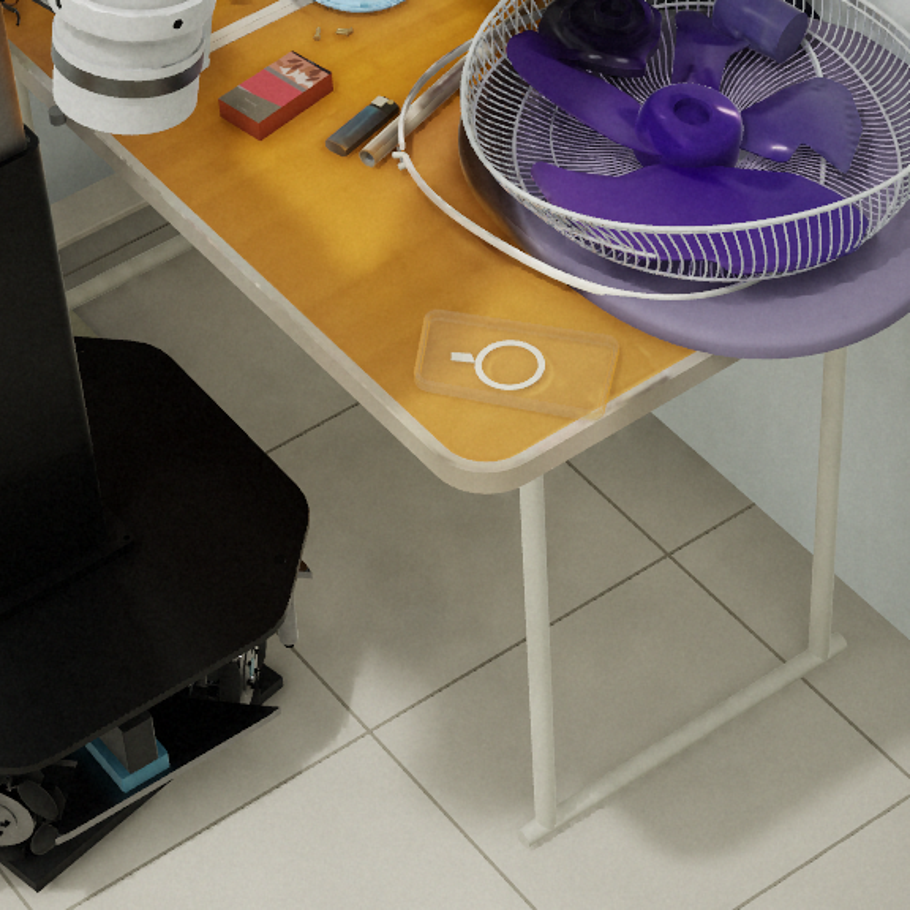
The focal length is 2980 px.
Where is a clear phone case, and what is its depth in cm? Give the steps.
Position in the image: (582, 357)
Edge pixels: (418, 345), (612, 380)
Size in pixels = √((612 - 418)² + (380 - 345)²) = 197 px
Physical size ≈ 16.5 cm
Distance = focal length × physical size / size in pixels = 2980 × 16.5 / 197 = 249.6 cm
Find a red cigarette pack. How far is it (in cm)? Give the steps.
Position in the image: (282, 105)
Edge pixels: (232, 124), (319, 66)
Size in pixels = √((319 - 232)² + (124 - 66)²) = 105 px
Physical size ≈ 9.8 cm
Distance = focal length × physical size / size in pixels = 2980 × 9.8 / 105 = 278.1 cm
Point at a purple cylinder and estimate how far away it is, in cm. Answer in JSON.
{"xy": [762, 27], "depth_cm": 265.1}
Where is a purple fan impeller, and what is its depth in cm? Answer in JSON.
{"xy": [673, 158], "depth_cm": 255.0}
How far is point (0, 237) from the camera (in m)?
2.62
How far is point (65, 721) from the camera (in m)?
2.81
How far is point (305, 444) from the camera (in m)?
3.40
